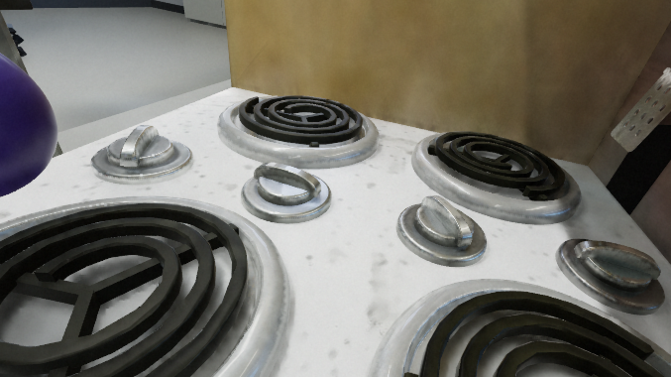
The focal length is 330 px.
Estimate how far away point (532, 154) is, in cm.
27.8
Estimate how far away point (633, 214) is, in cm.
24.9
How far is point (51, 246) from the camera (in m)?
0.120
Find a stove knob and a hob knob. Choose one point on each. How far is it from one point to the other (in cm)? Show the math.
Stove knob: at (147, 153), depth ≈ 19.5 cm
Hob knob: at (445, 232), depth ≈ 17.5 cm
Difference in the image plane ≈ 18.0 cm
Depth difference = 19.5 - 17.5 = 2.0 cm
Total distance = sqrt(difference in the image plane^2 + depth difference^2) = sqrt(18.0^2 + 2.0^2) = 18.1 cm
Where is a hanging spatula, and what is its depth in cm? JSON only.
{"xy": [668, 80], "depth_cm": 16.3}
